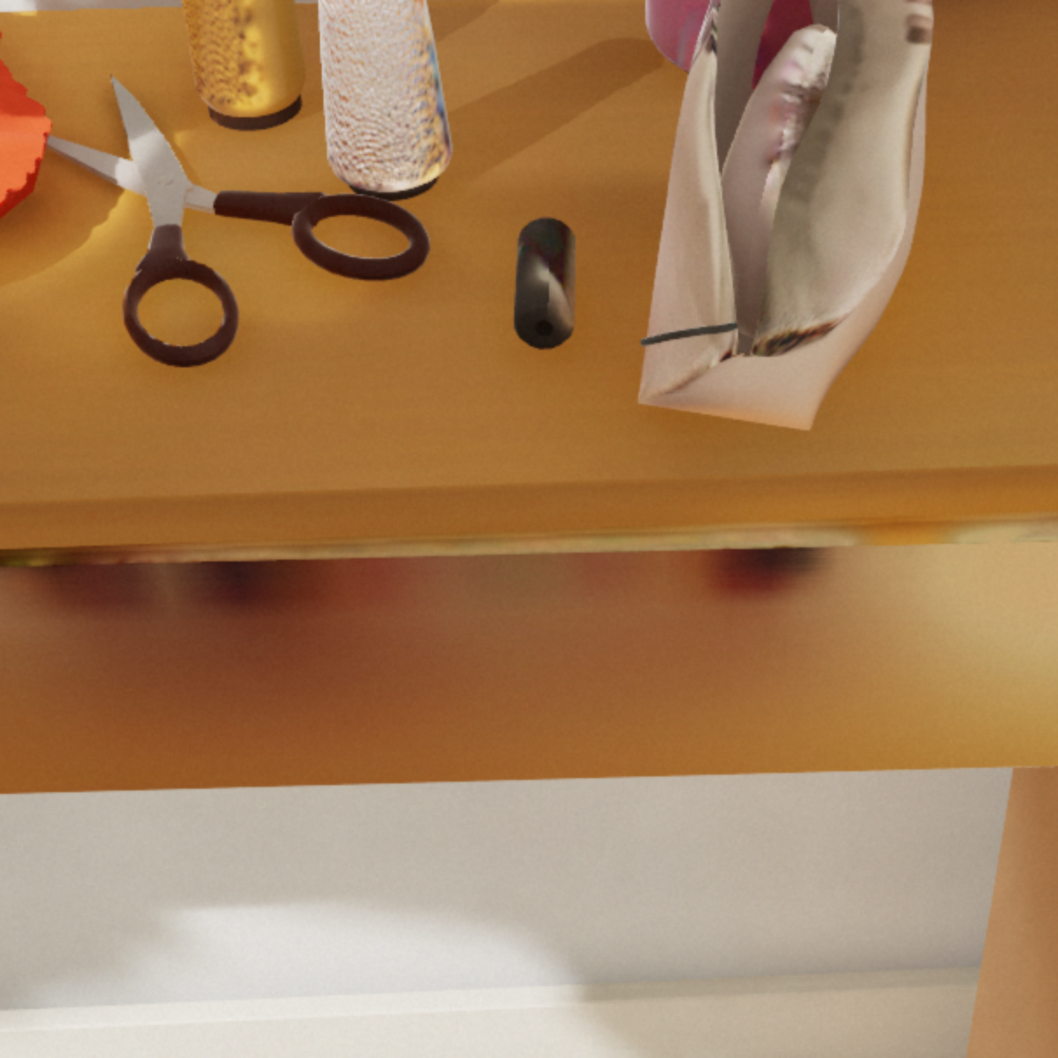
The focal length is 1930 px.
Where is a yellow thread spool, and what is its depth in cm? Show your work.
Pixel: (257, 81)
Endpoints: (187, 39), (299, 21)
Size in pixels = √((299 - 187)² + (39 - 21)²) = 113 px
Actual size ≈ 4.0 cm
Distance from the camera = focal length · actual size / size in pixels = 1930 · 4.0 / 113 = 68.3 cm
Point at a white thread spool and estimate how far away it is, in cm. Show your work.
Pixel: (375, 98)
Endpoints: (322, 72), (438, 64)
Size in pixels = √((438 - 322)² + (72 - 64)²) = 116 px
Actual size ≈ 3.8 cm
Distance from the camera = focal length · actual size / size in pixels = 1930 · 3.8 / 116 = 63.2 cm
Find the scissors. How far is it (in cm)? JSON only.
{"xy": [168, 254], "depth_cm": 62.5}
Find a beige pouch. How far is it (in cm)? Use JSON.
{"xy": [882, 102], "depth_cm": 54.3}
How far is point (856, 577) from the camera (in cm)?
57.4
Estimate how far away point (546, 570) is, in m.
0.569
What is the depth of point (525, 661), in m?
0.594
